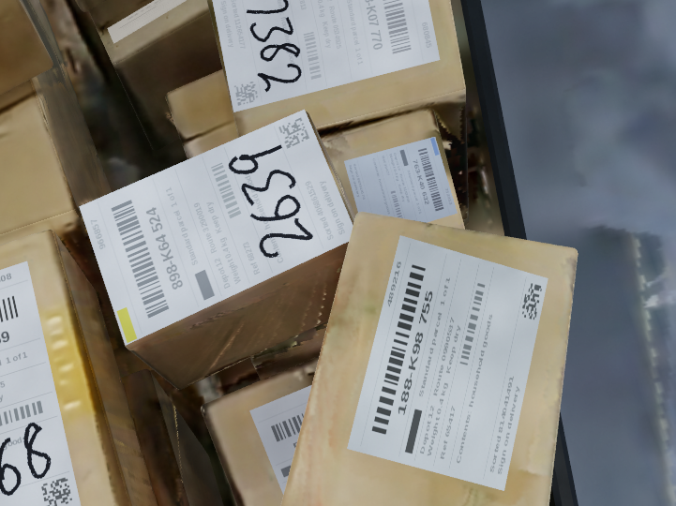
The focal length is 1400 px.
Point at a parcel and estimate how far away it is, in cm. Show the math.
Location: (477, 373)
Endpoints: (310, 389), (558, 422)
Size in pixels = √((558 − 310)² + (422 − 389)²) = 250 px
Real size ≈ 10.3 cm
Depth = focal length × real size ÷ size in pixels = 1400 × 10.3 ÷ 250 = 57.7 cm
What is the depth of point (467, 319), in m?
0.591
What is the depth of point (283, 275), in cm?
67.0
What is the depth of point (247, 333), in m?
0.720
